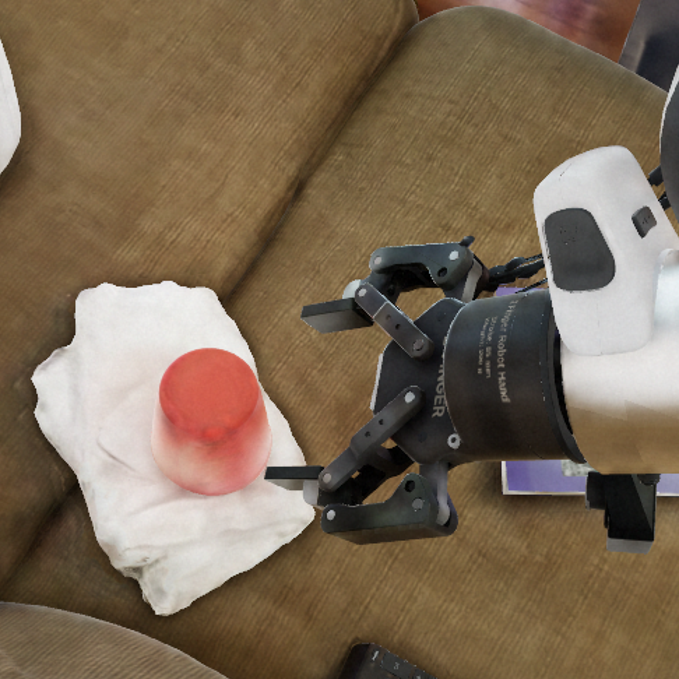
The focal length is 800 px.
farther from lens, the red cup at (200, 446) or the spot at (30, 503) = The spot at (30, 503).
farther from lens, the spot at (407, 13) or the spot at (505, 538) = The spot at (407, 13).
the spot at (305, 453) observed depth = 55.2cm.
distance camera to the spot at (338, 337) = 58.3cm.
